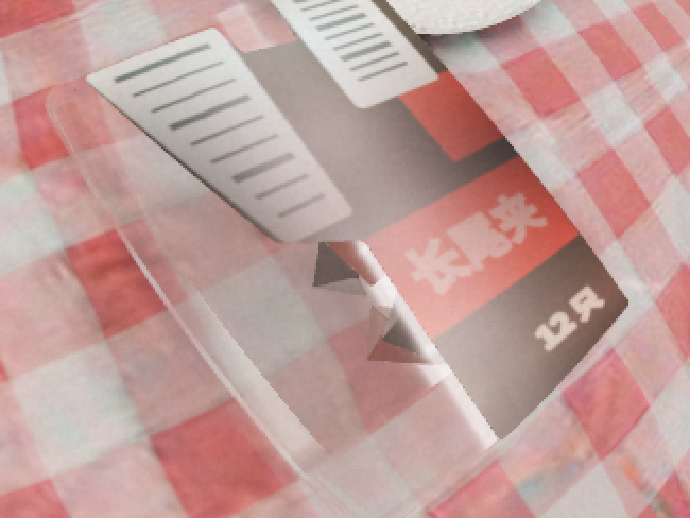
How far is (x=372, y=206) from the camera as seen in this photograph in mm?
97

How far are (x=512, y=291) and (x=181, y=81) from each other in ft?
0.25

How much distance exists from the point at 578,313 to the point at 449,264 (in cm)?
3.1

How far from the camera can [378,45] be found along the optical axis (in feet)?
0.35

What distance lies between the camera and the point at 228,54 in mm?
99

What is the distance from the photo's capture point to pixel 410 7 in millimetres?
189

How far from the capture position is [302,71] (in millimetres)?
102

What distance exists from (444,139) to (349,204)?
0.03 metres

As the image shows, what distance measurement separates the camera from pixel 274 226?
0.09 metres

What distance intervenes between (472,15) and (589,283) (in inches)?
5.28

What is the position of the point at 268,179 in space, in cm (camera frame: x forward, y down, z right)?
(9.4, -1.4, -1.4)

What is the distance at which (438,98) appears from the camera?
0.11 m

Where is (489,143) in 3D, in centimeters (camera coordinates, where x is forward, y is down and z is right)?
(10.7, -2.4, 3.1)

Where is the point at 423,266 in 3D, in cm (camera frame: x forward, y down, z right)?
(9.6, 0.2, 1.4)

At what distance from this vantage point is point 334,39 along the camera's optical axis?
10.6 centimetres

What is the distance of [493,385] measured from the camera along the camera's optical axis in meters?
0.09

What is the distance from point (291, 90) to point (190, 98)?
0.02 meters

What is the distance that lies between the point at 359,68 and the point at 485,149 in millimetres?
32
